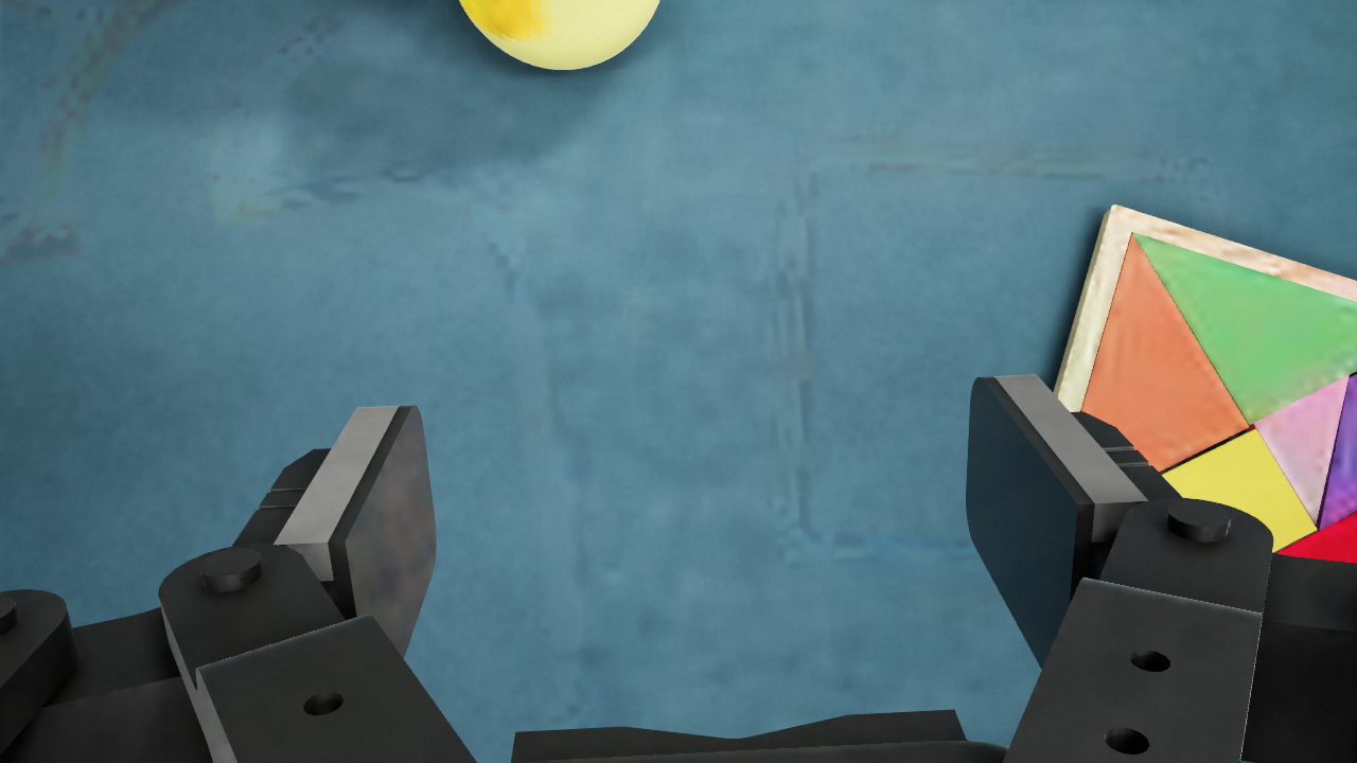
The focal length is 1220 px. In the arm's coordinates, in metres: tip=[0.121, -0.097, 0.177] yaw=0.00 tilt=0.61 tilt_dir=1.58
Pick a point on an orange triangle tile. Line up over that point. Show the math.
Orange triangle tile: pixel (1147, 342)
Spot straight below the gripper: (694, 598)
Error right in the image: about 0.148 m
Error up in the image: about 0.072 m
Image right, in the arm's axes = (cos(yaw), sin(yaw)) = (cos(0.00), sin(0.00)) = (1.000, 0.000)
Image up, in the arm's axes = (-sin(yaw), cos(yaw)) = (0.000, 1.000)
Move = error right * image right + error up * image up = 0.148 * (1.000, 0.000) + 0.072 * (0.000, 1.000) = (0.148, 0.072) m
Goal = tip + move = (0.121, -0.097) + (0.148, 0.072) = (0.269, -0.025) m
Distance to move = sqrt(0.148^2 + 0.072^2) = 0.165 m
Lined up before moving (within 0.02 m)? 0.165 >= 0.02, so no
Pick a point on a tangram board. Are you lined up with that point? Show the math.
Tangram board: pixel (1097, 311)
Spot straight below the gripper: (694, 598)
Error right in the image: about 0.134 m
Error up in the image: about 0.083 m
Image right, in the arm's axes = (cos(yaw), sin(yaw)) = (cos(0.00), sin(0.00)) = (1.000, 0.000)
Image up, in the arm's axes = (-sin(yaw), cos(yaw)) = (0.000, 1.000)
Move = error right * image right + error up * image up = 0.134 * (1.000, 0.000) + 0.083 * (0.000, 1.000) = (0.134, 0.083) m
Goal = tip + move = (0.121, -0.097) + (0.134, 0.083) = (0.255, -0.014) m
Distance to move = sqrt(0.134^2 + 0.083^2) = 0.158 m
Lined up (within 0.02 m)? 0.158 >= 0.02, so no
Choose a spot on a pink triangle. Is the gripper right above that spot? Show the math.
Pink triangle: pixel (1299, 445)
Spot straight below the gripper: (694, 598)
Error right in the image: about 0.190 m
Error up in the image: about 0.036 m
Image right, in the arm's axes = (cos(yaw), sin(yaw)) = (cos(0.00), sin(0.00)) = (1.000, 0.000)
Image up, in the arm's axes = (-sin(yaw), cos(yaw)) = (0.000, 1.000)
Move = error right * image right + error up * image up = 0.190 * (1.000, 0.000) + 0.036 * (0.000, 1.000) = (0.190, 0.036) m
Goal = tip + move = (0.121, -0.097) + (0.190, 0.036) = (0.311, -0.061) m
Distance to move = sqrt(0.190^2 + 0.036^2) = 0.193 m
Lined up (within 0.02 m)? 0.193 >= 0.02, so no
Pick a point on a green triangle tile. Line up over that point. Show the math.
Green triangle tile: pixel (1273, 348)
Spot straight below the gripper: (694, 598)
Error right in the image: about 0.188 m
Error up in the image: about 0.068 m
Image right, in the arm's axes = (cos(yaw), sin(yaw)) = (cos(0.00), sin(0.00)) = (1.000, 0.000)
Image up, in the arm's axes = (-sin(yaw), cos(yaw)) = (0.000, 1.000)
Move = error right * image right + error up * image up = 0.188 * (1.000, 0.000) + 0.068 * (0.000, 1.000) = (0.188, 0.068) m
Goal = tip + move = (0.121, -0.097) + (0.188, 0.068) = (0.309, -0.029) m
Distance to move = sqrt(0.188^2 + 0.068^2) = 0.200 m
Lined up before moving (within 0.02 m)? 0.200 >= 0.02, so no
